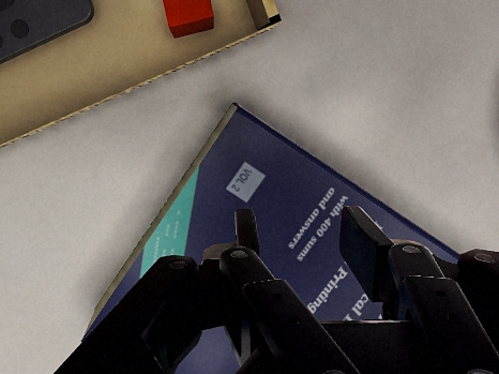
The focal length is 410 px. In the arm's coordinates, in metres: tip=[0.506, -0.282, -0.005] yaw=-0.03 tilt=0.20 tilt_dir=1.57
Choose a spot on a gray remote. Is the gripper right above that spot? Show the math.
Gray remote: at (25, 11)
Going straight down, the gripper lands at: (269, 195)
Error right in the image ≈ -0.154 m
Error up in the image ≈ 0.122 m
Image right, in the arm's axes = (cos(yaw), sin(yaw)) = (cos(-0.03), sin(-0.03)) = (1.000, -0.030)
Image up, in the arm's axes = (-sin(yaw), cos(yaw)) = (0.030, 1.000)
Move = error right * image right + error up * image up = -0.154 * (1.000, -0.030) + 0.122 * (0.030, 1.000) = (-0.150, 0.127) m
Goal = tip + move = (0.506, -0.282) + (-0.150, 0.127) = (0.356, -0.155) m
Length of the move = sqrt((-0.150)^2 + 0.127^2) = 0.197 m
Lined up (within 0.02 m)? 0.197 >= 0.02, so no
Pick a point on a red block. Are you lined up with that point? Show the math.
Red block: at (185, 10)
Going straight down, the gripper lands at: (269, 195)
Error right in the image ≈ -0.047 m
Error up in the image ≈ 0.113 m
Image right, in the arm's axes = (cos(yaw), sin(yaw)) = (cos(-0.03), sin(-0.03)) = (1.000, -0.030)
Image up, in the arm's axes = (-sin(yaw), cos(yaw)) = (0.030, 1.000)
Move = error right * image right + error up * image up = -0.047 * (1.000, -0.030) + 0.113 * (0.030, 1.000) = (-0.044, 0.114) m
Goal = tip + move = (0.506, -0.282) + (-0.044, 0.114) = (0.462, -0.168) m
Length of the move = sqrt((-0.044)^2 + 0.114^2) = 0.122 m
Lined up (within 0.02 m)? 0.122 >= 0.02, so no
